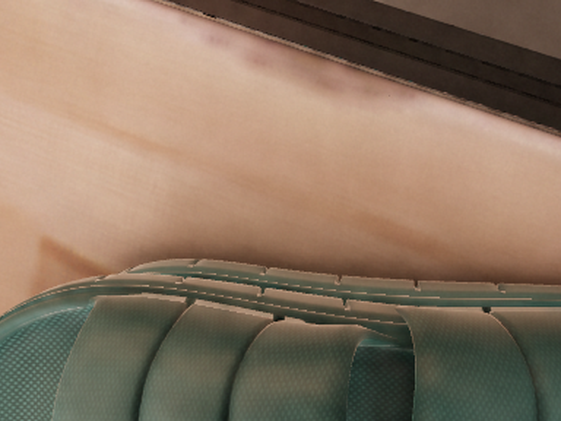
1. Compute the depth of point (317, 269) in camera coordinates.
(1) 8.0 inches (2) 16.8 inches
1
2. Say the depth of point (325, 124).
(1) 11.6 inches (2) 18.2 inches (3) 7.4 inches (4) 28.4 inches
3
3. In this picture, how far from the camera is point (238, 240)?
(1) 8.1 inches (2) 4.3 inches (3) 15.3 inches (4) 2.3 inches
1
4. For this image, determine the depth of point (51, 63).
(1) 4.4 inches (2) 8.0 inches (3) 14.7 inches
2
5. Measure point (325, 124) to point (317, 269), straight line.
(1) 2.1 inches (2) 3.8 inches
1
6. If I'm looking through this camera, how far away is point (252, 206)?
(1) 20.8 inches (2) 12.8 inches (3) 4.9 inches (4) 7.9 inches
4
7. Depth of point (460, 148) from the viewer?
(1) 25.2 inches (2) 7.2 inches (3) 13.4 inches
2
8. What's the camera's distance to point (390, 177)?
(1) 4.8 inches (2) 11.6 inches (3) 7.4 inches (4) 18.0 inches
3
